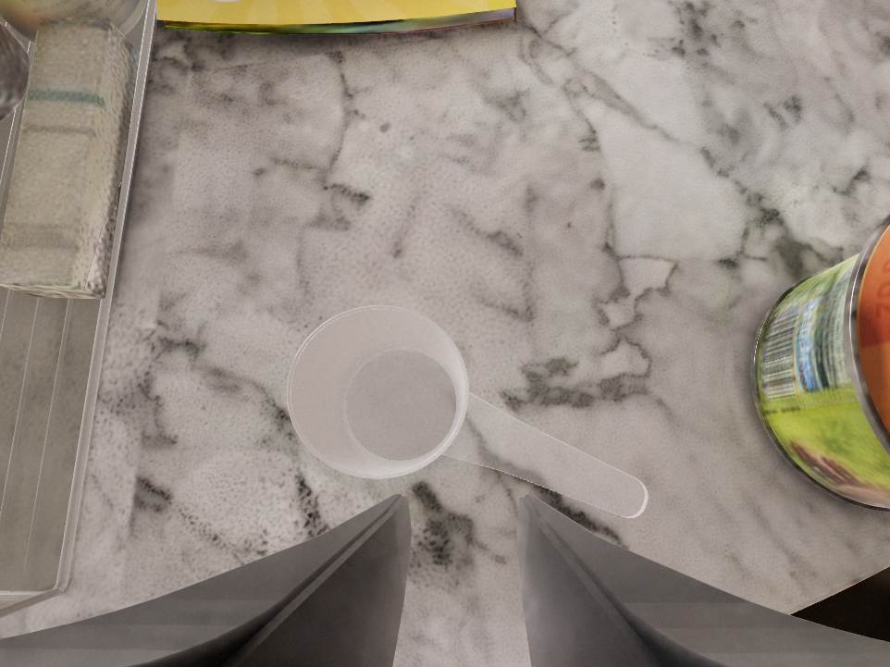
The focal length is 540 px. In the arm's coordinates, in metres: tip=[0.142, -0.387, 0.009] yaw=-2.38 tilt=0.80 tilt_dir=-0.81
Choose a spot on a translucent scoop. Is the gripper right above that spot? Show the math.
Translucent scoop: at (341, 391)
Going straight down, the gripper lands at: (468, 485)
Error right in the image ~ -0.044 m
Error up in the image ~ 0.032 m
Image right, in the arm's axes = (cos(yaw), sin(yaw)) = (cos(-2.38), sin(-2.38)) = (-0.724, -0.690)
Image up, in the arm's axes = (-sin(yaw), cos(yaw)) = (0.690, -0.724)
Move = error right * image right + error up * image up = -0.044 * (-0.724, -0.690) + 0.032 * (0.690, -0.724) = (0.054, 0.007) m
New position = tip + move = (0.142, -0.387) + (0.054, 0.007) = (0.196, -0.380) m
Length of the move = sqrt(0.054**2 + 0.007**2) = 0.054 m
Lined up (within 0.02 m)? 0.054 >= 0.02, so no
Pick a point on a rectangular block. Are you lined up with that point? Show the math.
Rectangular block: at (102, 254)
Going straight down, the gripper lands at: (468, 485)
Error right in the image ~ -0.126 m
Error up in the image ~ 0.079 m
Image right, in the arm's axes = (cos(yaw), sin(yaw)) = (cos(-2.38), sin(-2.38)) = (-0.724, -0.690)
Image up, in the arm's axes = (-sin(yaw), cos(yaw)) = (0.690, -0.724)
Move = error right * image right + error up * image up = -0.126 * (-0.724, -0.690) + 0.079 * (0.690, -0.724) = (0.146, 0.030) m
New position = tip + move = (0.142, -0.387) + (0.146, 0.030) = (0.288, -0.357) m
Length of the move = sqrt(0.146**2 + 0.030**2) = 0.149 m
Lined up (within 0.02 m)? 0.149 >= 0.02, so no
